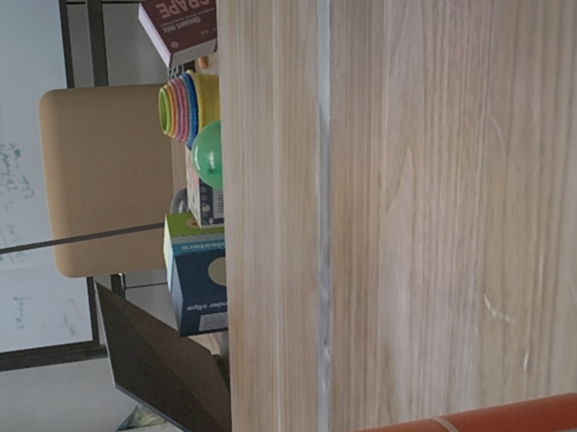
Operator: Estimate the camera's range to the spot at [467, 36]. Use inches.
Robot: About 10.3in
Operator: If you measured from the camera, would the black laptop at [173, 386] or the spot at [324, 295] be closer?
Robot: The spot at [324, 295]
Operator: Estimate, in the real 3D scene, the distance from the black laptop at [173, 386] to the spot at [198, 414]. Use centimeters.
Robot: About 4.6cm
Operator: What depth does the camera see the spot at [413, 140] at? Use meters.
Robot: About 0.309m
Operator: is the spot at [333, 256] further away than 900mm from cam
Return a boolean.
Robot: False
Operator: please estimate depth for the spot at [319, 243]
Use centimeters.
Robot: About 43.6cm
